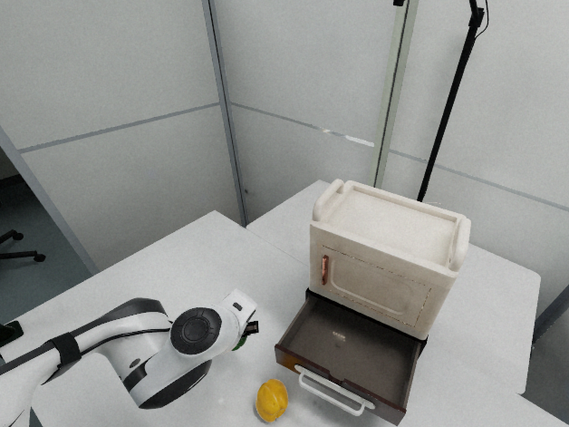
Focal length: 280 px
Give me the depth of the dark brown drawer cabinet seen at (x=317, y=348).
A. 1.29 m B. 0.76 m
B
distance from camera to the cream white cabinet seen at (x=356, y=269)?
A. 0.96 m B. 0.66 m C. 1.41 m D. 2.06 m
B
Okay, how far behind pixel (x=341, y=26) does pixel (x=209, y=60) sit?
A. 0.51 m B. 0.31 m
A
